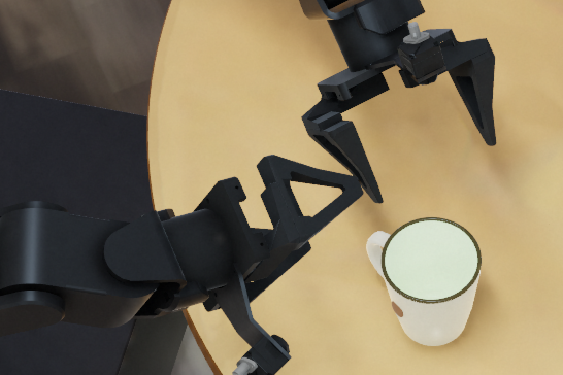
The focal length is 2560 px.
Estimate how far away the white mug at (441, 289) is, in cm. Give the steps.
True span ≈ 10.1 cm
Edges: (410, 221), (461, 332)
Apparent span = √((461 - 410)² + (332 - 221)²) = 122 px
Distance from the camera = focal length × true span / apparent span = 2560 × 10.1 / 122 = 211.9 cm
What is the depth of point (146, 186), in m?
2.753
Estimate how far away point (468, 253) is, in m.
2.012
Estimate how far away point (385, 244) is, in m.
1.999
